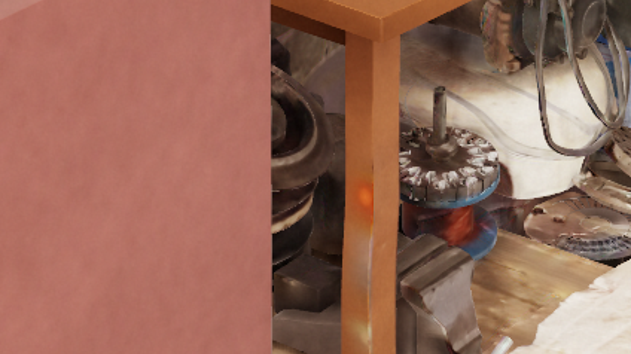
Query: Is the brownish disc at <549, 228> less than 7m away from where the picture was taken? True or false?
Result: True.
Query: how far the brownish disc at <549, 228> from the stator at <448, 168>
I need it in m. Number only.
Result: 0.2
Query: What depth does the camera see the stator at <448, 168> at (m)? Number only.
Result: 3.2
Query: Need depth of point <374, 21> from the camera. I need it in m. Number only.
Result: 2.7
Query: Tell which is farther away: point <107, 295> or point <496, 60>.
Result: point <496, 60>
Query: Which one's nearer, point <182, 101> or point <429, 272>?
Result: point <182, 101>
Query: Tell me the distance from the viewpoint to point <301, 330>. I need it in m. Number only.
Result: 3.1
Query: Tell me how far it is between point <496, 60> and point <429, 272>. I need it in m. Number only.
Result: 0.5
